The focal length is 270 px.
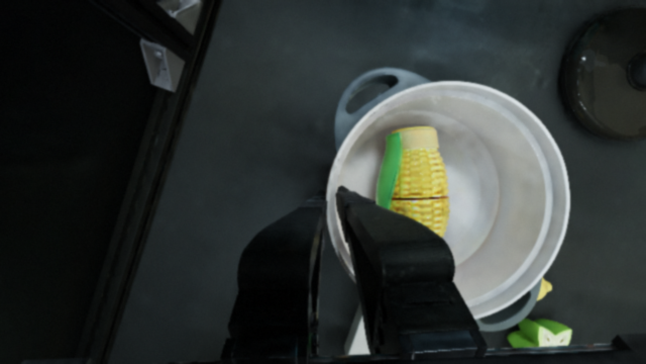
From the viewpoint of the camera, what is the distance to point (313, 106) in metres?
0.246

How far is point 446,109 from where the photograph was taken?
157mm

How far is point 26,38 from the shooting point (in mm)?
133

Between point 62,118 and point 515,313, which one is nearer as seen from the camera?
point 515,313

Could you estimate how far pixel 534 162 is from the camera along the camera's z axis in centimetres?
13.7

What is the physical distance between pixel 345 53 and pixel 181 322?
0.973 feet

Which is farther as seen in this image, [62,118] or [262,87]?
[262,87]

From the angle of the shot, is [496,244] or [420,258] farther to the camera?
[496,244]

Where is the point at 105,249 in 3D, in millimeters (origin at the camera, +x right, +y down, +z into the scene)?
(-201, 62, 248)

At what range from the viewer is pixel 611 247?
0.830 feet

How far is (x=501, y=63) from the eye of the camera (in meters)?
0.243

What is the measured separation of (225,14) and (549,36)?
0.291 metres

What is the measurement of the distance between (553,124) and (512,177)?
14.2 cm

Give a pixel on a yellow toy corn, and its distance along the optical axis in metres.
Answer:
(428, 163), 0.148 metres

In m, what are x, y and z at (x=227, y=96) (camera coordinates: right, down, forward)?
(-0.087, -0.078, 0.245)

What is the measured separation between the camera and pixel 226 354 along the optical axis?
5.9 cm

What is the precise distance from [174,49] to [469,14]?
25.0cm

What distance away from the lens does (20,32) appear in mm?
129
